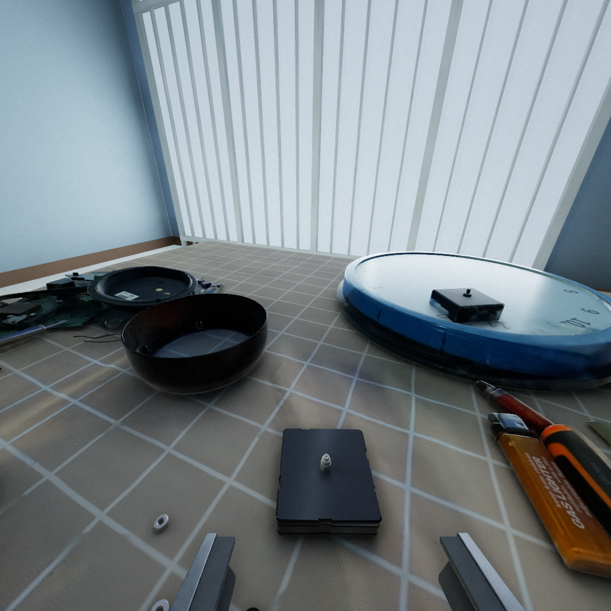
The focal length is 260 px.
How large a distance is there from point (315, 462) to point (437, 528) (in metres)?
0.07

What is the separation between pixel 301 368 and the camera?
0.870ft

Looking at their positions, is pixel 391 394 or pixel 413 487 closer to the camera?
pixel 413 487

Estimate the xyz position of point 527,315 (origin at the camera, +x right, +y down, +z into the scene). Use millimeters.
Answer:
(245, 12, 283)

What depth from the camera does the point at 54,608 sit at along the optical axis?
0.374ft

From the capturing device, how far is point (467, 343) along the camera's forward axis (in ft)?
0.81

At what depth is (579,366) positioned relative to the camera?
0.24m

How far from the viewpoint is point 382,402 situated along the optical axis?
8.88 inches

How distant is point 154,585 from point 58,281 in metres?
0.43

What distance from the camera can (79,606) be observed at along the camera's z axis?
0.12m

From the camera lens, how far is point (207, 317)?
32.7cm

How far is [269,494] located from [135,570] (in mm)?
71

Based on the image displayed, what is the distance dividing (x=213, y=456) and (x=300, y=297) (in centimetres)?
28.2

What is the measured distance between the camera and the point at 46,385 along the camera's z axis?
0.777 ft

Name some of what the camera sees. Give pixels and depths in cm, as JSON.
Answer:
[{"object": "black square clock movement", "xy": [316, 491], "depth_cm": 14.5}, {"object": "round black casing", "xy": [176, 355], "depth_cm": 27.3}, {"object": "blue rimmed round disc", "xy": [554, 309], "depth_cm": 29.8}, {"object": "orange lighter", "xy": [567, 513], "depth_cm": 14.0}]

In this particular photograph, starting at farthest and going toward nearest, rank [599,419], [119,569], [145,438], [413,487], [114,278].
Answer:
[114,278] > [599,419] > [145,438] > [413,487] > [119,569]

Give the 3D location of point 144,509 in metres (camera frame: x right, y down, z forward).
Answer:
(-0.093, 0.119, 0.149)

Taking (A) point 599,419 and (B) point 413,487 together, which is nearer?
(B) point 413,487
